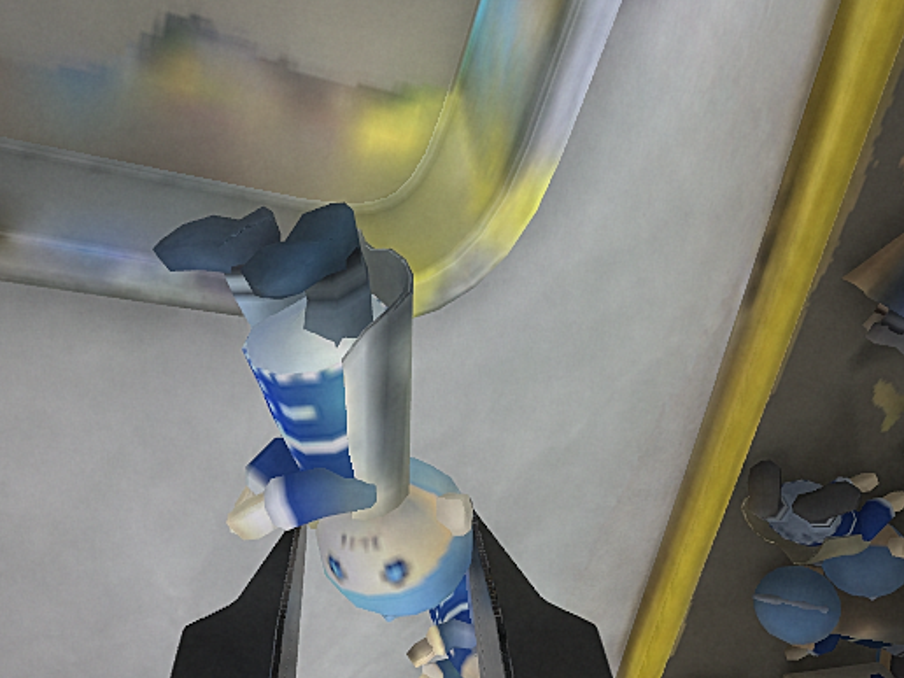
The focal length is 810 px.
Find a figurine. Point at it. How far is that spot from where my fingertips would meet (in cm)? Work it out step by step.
Where the fingertips would meet: pixel (385, 508), depth ≈ 12.9 cm
Figurine: pixel (303, 323), depth ≈ 9.4 cm
Forward = object depth − fingertip depth = 9.4 − 12.9 = -3.5 cm
Right of the fingertips ≈ -1.0 cm
Down from the fingertips ≈ -2.5 cm
Total distance = √(forward² + right² + down²) = √((-3.5)² + (-1.0)² + (-2.5)²) = 4.4 cm
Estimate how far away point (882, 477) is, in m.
0.25
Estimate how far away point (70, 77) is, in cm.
13.9
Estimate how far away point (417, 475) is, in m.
0.12
